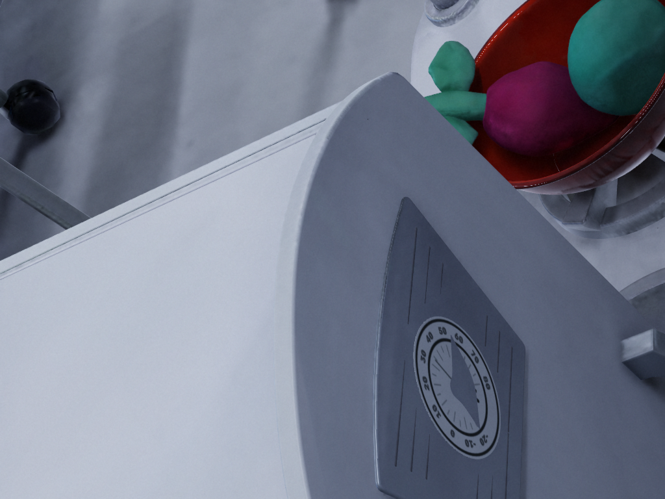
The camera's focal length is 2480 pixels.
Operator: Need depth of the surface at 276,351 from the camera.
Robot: 0.853 m
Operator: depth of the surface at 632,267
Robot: 1.408 m
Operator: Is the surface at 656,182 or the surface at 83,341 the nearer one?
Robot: the surface at 83,341
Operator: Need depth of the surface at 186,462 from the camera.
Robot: 0.932 m
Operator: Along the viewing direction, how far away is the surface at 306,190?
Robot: 0.892 m
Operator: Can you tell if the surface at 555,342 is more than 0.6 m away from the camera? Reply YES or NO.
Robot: YES
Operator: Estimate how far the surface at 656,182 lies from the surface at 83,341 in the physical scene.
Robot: 0.505 m
